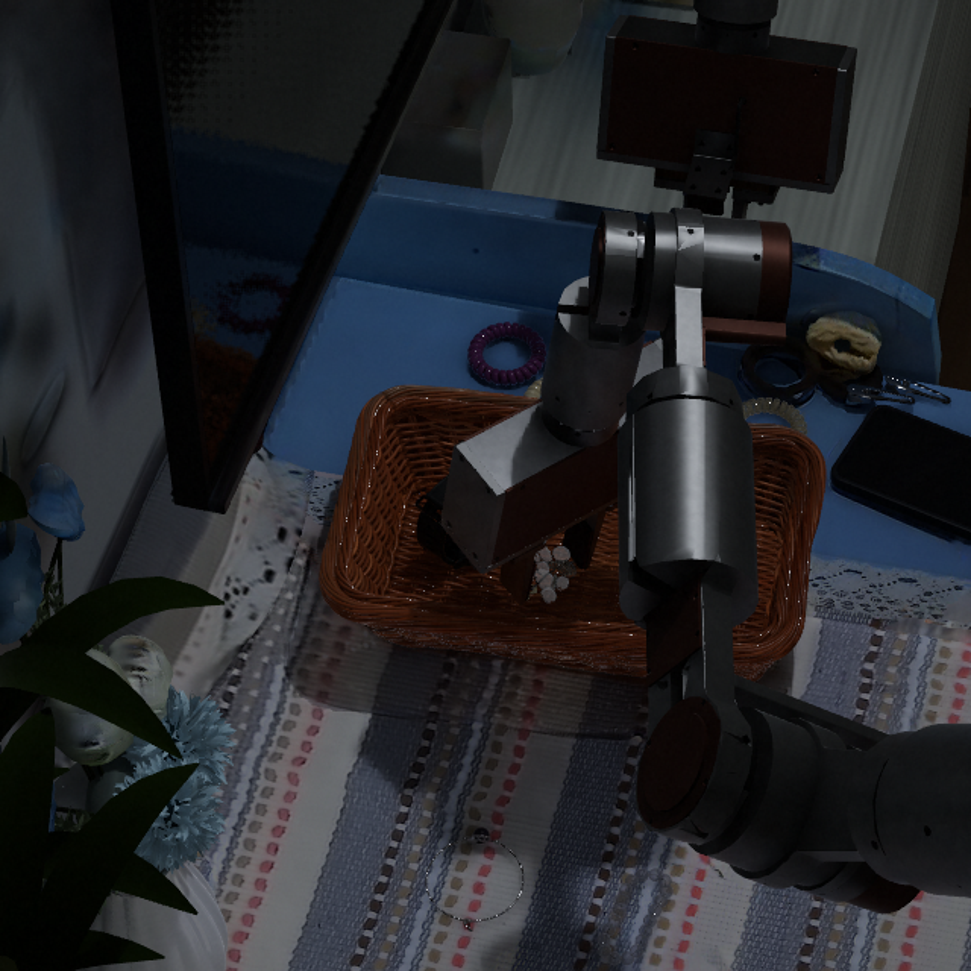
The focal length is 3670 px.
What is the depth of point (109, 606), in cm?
171.7
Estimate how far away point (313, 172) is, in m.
2.224
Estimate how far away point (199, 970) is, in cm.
204.3
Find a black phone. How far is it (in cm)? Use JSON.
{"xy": [915, 460], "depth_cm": 236.7}
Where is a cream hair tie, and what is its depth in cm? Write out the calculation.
Pixel: (845, 328)
Edges: (805, 335), (876, 355)
Apparent size = sqrt((876 - 805)^2 + (355 - 335)^2) = 74 px
Actual size ≈ 4.9 cm
Depth = focal length * actual size / apparent size = 3670 * 4.9 / 74 = 243.0 cm
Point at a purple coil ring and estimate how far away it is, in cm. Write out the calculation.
Pixel: (472, 357)
Edges: (467, 353), (545, 353)
Apparent size = 545 - 467 = 78 px
Actual size ≈ 5.2 cm
Depth = focal length * actual size / apparent size = 3670 * 5.2 / 78 = 244.7 cm
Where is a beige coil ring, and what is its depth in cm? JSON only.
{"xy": [794, 416], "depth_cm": 239.6}
